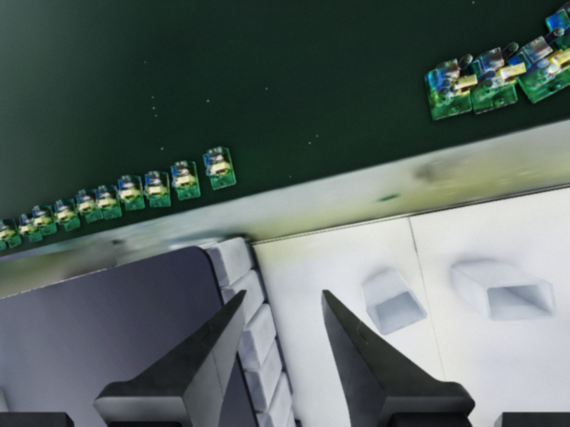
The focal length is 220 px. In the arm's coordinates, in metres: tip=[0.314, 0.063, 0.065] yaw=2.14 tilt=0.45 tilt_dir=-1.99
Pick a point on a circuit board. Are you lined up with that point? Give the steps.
Circuit board: at (151, 191)
Going straight down, the gripper lands at: (305, 258)
Offset right in the image ≈ -0.190 m
Offset up in the image ≈ 0.068 m
Image right, in the arm's axes = (cos(yaw), sin(yaw)) = (cos(2.14), sin(2.14)) = (-0.539, 0.842)
Image up, in the arm's axes = (-sin(yaw), cos(yaw)) = (-0.842, -0.539)
Move = offset right × image right + offset up × image up = -0.190 × (-0.539, 0.842) + 0.068 × (-0.842, -0.539) = (0.045, -0.197) m
New position = tip + move = (0.314, 0.063) + (0.045, -0.197) = (0.359, -0.134) m
Length of the move = √(0.045² + (-0.197)²) = 0.202 m
Lined up (within 0.02 m)? 0.202 ≥ 0.02, so no
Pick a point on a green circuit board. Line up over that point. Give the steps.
Green circuit board: at (554, 77)
Going straight down, the gripper lands at: (305, 258)
Offset right in the image ≈ 0.196 m
Offset up in the image ≈ 0.158 m
Image right, in the arm's axes = (cos(yaw), sin(yaw)) = (cos(2.14), sin(2.14)) = (-0.539, 0.842)
Image up, in the arm's axes = (-sin(yaw), cos(yaw)) = (-0.842, -0.539)
Move = offset right × image right + offset up × image up = 0.196 × (-0.539, 0.842) + 0.158 × (-0.842, -0.539) = (-0.239, 0.080) m
New position = tip + move = (0.314, 0.063) + (-0.239, 0.080) = (0.075, 0.143) m
Length of the move = √((-0.239)² + 0.080²) = 0.252 m
Lined up before moving (within 0.02 m)? 0.252 ≥ 0.02, so no
